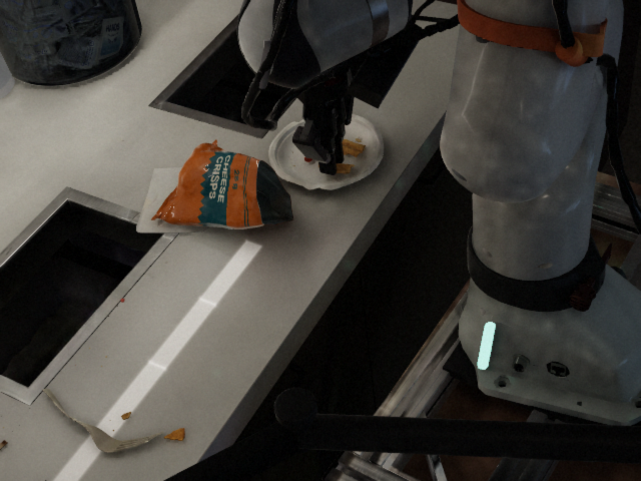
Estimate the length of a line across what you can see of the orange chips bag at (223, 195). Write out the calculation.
Actual span ≈ 9.0 cm
Opposite edges: (221, 227), (227, 151)
Span in the image = √((227 - 221)² + (227 - 151)²) = 76 px
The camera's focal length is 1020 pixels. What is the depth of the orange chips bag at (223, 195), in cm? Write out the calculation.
Distance = focal length · actual span / span in the image = 1020 · 9.0 / 76 = 120.8 cm
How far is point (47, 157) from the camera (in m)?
1.373
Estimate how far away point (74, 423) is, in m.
1.063
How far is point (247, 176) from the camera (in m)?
1.168
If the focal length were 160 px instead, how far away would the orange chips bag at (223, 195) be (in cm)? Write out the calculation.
Distance = focal length · actual span / span in the image = 160 · 9.0 / 76 = 18.9 cm
